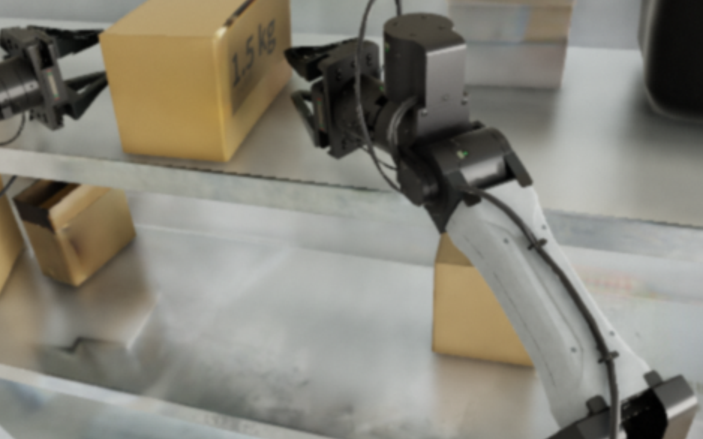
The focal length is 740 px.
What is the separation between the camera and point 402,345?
1106 millimetres

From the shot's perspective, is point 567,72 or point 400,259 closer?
point 567,72

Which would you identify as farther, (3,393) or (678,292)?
(3,393)

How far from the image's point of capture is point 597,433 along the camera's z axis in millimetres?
482

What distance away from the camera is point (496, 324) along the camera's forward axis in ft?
3.382

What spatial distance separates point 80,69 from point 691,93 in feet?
2.493

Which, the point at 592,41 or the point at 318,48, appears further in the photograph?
the point at 592,41

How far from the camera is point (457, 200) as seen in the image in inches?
22.23

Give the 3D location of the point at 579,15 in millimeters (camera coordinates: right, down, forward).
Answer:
(288, -258, 966)

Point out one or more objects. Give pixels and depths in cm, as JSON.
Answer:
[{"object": "open carton", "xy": [48, 215], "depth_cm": 115.7}, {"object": "long carton", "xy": [173, 101], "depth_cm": 75.2}]

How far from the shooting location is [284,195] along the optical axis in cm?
75.8

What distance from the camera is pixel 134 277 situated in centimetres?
126.4

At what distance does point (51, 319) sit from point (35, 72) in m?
0.556

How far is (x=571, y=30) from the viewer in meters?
0.979

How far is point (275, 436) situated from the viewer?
1.006 meters

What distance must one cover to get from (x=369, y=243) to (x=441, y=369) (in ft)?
0.964

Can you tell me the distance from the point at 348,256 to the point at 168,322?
0.329m

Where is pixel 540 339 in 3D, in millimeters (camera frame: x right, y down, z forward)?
(136, 87, 536)
